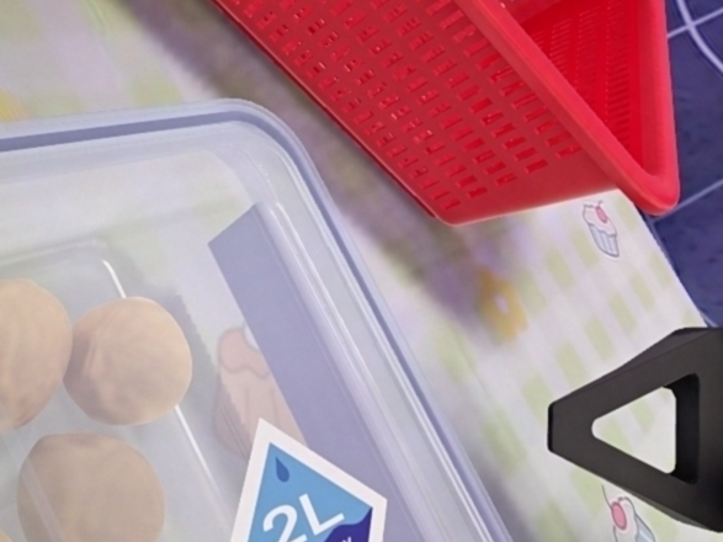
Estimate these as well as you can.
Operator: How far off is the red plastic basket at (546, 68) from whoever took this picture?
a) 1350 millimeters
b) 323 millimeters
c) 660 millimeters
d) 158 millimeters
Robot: b)
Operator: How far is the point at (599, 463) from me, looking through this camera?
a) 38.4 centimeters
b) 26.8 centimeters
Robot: b)
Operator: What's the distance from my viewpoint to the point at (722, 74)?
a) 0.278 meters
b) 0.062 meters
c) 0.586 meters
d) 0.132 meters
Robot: c)
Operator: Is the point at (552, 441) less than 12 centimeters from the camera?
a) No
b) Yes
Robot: a)
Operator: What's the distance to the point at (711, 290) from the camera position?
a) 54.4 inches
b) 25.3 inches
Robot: b)
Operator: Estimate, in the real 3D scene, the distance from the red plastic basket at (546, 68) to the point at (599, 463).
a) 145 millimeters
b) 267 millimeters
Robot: a)
